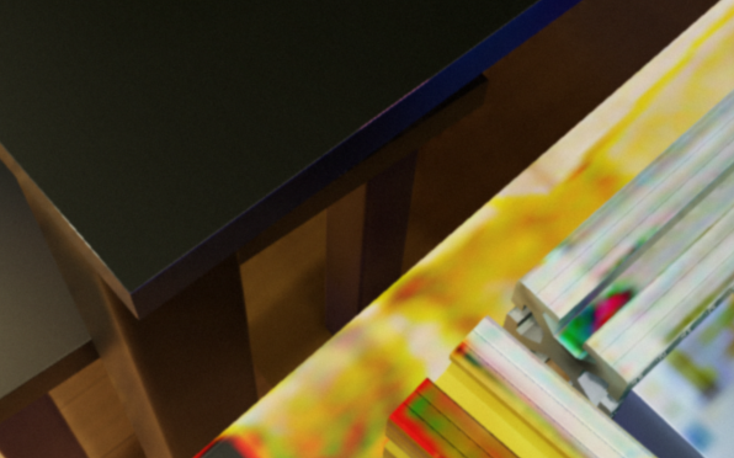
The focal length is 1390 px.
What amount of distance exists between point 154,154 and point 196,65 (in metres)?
0.035

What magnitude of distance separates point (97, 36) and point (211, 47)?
3.8 cm

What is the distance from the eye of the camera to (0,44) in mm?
464

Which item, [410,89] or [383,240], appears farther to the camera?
[383,240]

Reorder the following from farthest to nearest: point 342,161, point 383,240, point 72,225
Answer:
point 383,240 → point 342,161 → point 72,225

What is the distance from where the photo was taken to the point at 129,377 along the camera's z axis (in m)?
0.668

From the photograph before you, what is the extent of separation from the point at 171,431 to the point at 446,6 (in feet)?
1.089

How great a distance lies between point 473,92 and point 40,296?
0.877ft

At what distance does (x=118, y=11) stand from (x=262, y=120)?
64 mm

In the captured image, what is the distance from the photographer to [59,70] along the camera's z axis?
1.513 feet

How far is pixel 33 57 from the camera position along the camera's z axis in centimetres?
46.3

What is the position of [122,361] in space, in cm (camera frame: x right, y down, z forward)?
(-11.4, 6.2, 64.8)

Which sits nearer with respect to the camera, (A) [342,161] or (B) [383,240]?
(A) [342,161]

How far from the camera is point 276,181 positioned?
1.467ft

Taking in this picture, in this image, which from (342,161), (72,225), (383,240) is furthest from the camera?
(383,240)

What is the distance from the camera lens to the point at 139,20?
1.541ft

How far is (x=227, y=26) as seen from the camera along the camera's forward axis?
1.541ft

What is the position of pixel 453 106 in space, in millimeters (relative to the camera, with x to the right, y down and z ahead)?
(49, -70, 794)

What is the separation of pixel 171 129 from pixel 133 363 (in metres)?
0.190

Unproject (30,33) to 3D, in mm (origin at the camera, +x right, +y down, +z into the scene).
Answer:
(-113, -65, 466)

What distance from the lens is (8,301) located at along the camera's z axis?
73.3 centimetres

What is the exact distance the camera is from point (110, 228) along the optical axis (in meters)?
0.439
